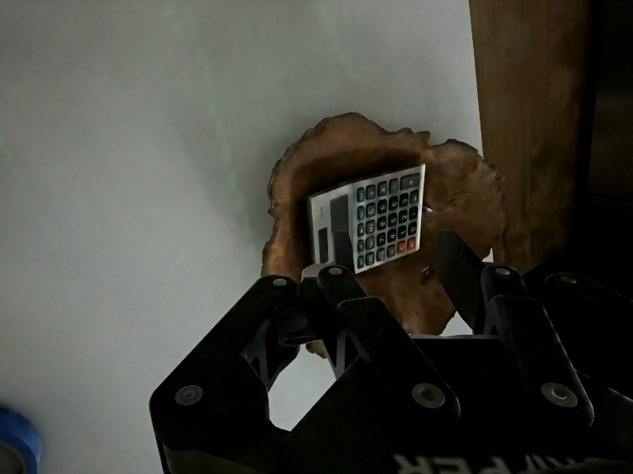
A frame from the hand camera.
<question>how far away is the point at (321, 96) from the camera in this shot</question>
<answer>34.9 centimeters</answer>
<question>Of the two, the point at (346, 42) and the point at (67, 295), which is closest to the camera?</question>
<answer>the point at (67, 295)</answer>
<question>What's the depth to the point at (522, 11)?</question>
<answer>148.6 centimeters</answer>
